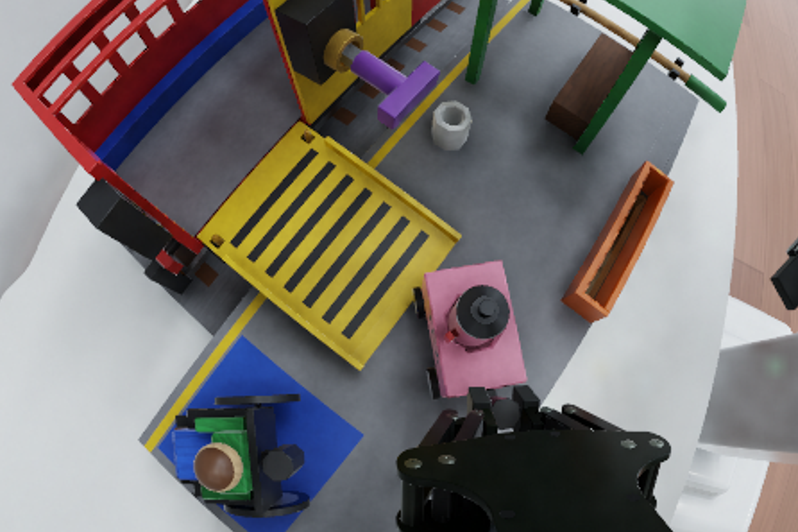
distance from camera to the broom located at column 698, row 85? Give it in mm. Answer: The depth of the broom located at column 698, row 85 is 307 millimetres.
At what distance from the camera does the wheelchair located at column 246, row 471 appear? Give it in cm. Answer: The camera is separated from the wheelchair located at column 246, row 471 by 17.3 centimetres.
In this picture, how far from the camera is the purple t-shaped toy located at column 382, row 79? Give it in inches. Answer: Along the camera's viewing axis, the purple t-shaped toy located at column 382, row 79 is 7.7 inches out.
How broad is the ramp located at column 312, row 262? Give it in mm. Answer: The physical width of the ramp located at column 312, row 262 comes out to 124 millimetres.
